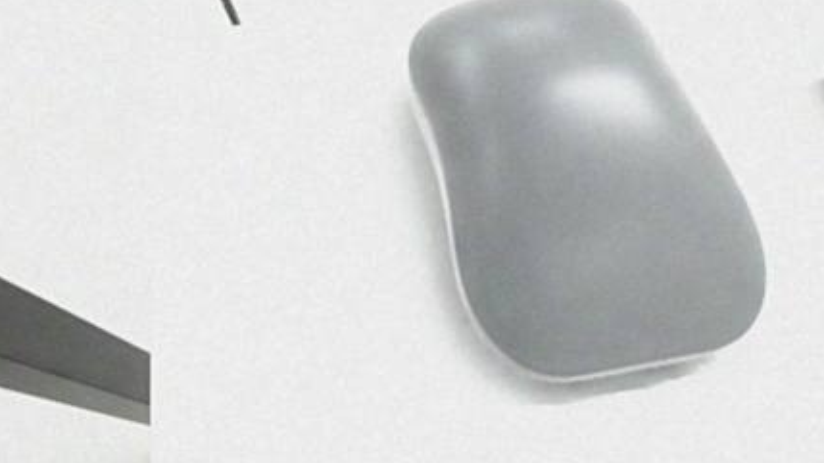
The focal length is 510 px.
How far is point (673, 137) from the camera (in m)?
0.096
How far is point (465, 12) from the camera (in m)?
0.121
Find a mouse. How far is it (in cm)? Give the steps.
Position in the image: (575, 131)
Endpoints: (445, 212), (716, 143)
Apparent span = √((716 − 445)² + (212 − 143)²) = 280 px
Actual span ≈ 5.4 cm
Depth = focal length × actual span ÷ apparent span = 510 × 5.4 ÷ 280 = 9.8 cm
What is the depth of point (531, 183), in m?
0.096
